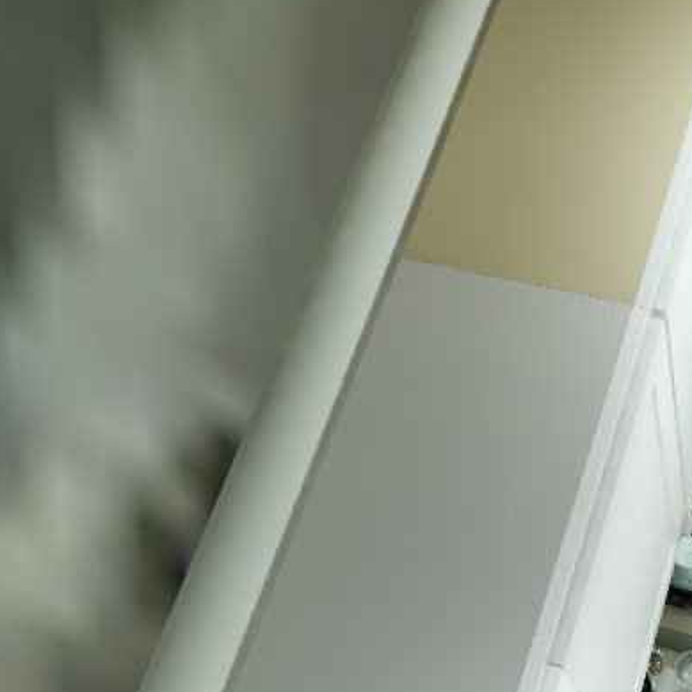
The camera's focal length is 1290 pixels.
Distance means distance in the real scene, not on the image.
direct distance the spot at pixel (518,153)–the spot at pixel (306,445): 1.5 ft
direct distance the spot at pixel (397,337)–the spot at pixel (420,593): 1.0 ft
direct distance the spot at pixel (653,493)–the spot at pixel (367,482): 1.6 ft
lens-to-spot at pixel (306,445) distance: 4.9 ft
the spot at pixel (653,493) depth (from camera): 5.7 ft
distance from camera to the spot at pixel (367,482): 4.8 ft
